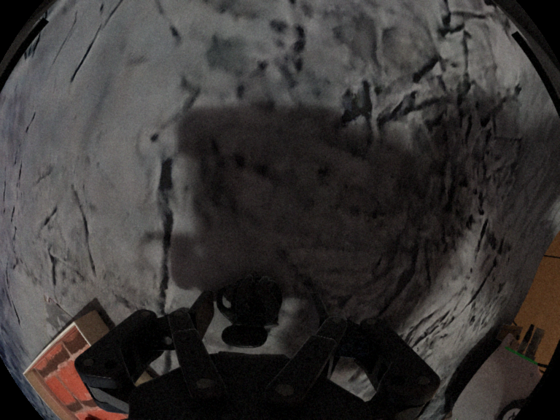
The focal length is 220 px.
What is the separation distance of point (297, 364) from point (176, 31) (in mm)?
233

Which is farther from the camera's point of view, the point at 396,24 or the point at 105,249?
the point at 105,249

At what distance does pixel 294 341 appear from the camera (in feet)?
0.540

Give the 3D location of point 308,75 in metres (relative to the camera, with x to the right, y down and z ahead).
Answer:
(0.021, -0.099, 0.138)

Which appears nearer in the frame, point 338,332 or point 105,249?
point 338,332

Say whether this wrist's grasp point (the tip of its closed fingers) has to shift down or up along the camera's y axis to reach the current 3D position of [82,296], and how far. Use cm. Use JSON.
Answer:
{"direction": "down", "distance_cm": 2.5}

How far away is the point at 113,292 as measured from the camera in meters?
0.158

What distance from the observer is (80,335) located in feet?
0.471

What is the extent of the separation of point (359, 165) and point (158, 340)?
17.6 centimetres

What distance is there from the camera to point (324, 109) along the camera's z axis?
145 millimetres

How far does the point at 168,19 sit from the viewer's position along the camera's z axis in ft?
0.394

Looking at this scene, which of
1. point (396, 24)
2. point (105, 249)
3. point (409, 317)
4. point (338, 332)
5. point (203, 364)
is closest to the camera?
point (203, 364)

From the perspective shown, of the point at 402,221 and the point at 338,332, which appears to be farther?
the point at 402,221

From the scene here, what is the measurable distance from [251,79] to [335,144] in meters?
0.079

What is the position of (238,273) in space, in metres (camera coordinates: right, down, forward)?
(-0.032, 0.048, 0.158)

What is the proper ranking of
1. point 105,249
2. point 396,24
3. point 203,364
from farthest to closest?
point 105,249
point 396,24
point 203,364

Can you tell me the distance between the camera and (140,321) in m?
0.084

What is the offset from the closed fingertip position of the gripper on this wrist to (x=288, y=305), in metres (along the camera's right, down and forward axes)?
(0.021, 0.008, 0.007)

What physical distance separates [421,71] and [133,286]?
0.323 metres

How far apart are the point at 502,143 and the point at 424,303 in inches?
8.43

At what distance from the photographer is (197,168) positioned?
5.96 inches

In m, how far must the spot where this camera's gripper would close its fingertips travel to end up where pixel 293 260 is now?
0.039

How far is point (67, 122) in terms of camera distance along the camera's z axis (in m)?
0.142

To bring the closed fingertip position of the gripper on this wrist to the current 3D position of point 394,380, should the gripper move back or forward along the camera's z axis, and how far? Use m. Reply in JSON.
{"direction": "back", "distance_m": 0.099}

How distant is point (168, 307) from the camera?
16.1 cm

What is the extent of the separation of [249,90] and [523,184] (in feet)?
1.215

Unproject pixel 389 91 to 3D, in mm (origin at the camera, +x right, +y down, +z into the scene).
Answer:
(88, -96, 143)
